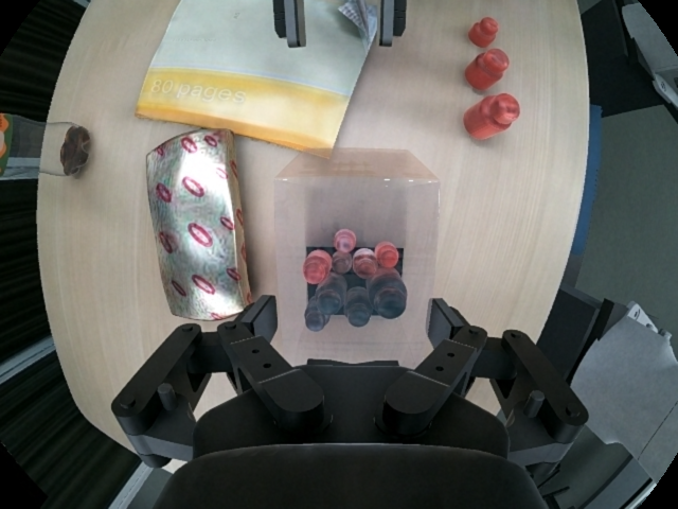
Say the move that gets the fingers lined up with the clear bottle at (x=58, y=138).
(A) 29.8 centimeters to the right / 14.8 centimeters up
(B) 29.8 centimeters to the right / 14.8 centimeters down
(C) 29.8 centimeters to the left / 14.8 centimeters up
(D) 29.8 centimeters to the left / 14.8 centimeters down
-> C
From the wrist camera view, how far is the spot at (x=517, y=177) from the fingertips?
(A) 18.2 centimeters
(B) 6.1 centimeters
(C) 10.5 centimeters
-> A
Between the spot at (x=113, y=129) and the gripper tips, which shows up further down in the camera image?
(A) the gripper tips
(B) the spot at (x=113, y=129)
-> A
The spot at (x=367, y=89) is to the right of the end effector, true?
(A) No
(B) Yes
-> B
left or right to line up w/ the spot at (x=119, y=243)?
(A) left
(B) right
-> A
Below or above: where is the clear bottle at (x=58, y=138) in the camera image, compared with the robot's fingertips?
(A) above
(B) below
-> A
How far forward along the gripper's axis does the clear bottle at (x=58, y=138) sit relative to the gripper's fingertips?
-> 1.8 centimeters.
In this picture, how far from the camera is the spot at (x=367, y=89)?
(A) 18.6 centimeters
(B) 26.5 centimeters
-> A
